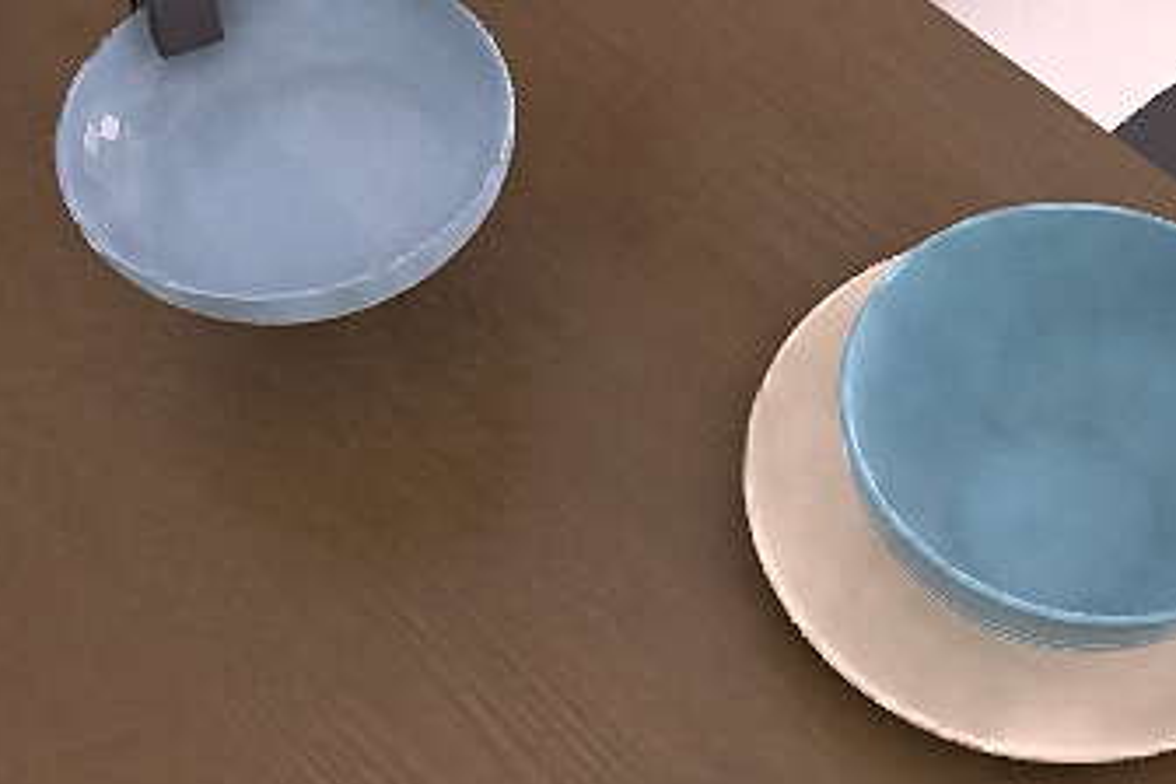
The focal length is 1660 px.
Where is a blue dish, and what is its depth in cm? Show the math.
Position in the image: (414, 99)
Edge pixels: (56, 162), (507, 162)
Size in pixels = 507 − 56 = 451 px
Real size ≈ 13.7 cm
Distance from the camera = focal length × real size / size in pixels = 1660 × 13.7 / 451 = 50.4 cm
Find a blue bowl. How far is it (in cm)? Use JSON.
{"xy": [1013, 369], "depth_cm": 53.5}
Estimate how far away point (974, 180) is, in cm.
59.8
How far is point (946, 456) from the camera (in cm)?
53.0
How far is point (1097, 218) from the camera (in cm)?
49.9
